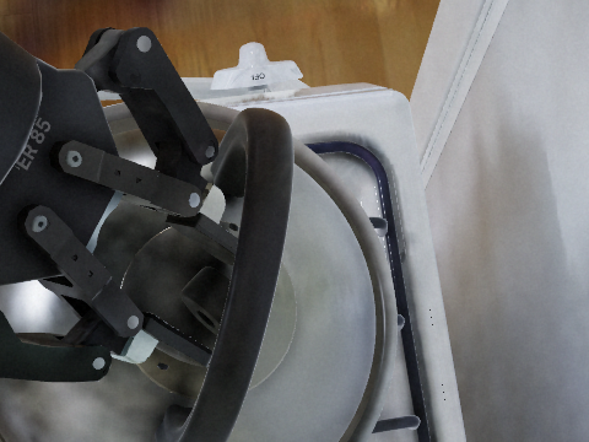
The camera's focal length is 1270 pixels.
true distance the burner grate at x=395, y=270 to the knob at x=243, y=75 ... 16.6 cm.
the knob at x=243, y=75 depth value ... 81.1 cm.
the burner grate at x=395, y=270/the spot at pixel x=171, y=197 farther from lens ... The burner grate at x=395, y=270.
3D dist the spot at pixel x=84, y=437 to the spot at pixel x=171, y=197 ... 12.0 cm.
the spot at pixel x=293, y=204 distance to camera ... 55.4 cm.
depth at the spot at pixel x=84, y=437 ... 52.5 cm.
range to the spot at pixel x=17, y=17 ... 176.4 cm.
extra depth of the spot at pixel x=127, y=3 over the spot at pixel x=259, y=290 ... 134.9 cm.
